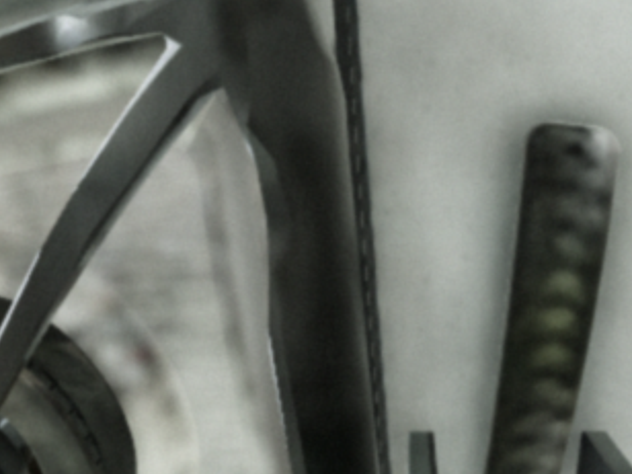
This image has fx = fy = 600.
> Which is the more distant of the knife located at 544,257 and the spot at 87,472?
The spot at 87,472
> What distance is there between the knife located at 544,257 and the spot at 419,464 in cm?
~5.9cm
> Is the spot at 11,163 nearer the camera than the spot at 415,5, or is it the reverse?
The spot at 415,5
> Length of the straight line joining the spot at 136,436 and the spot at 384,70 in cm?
~15.7cm
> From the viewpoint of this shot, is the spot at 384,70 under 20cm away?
Yes
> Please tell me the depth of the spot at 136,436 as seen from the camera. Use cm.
~21.2cm
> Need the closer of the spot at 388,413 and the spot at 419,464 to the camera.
The spot at 419,464
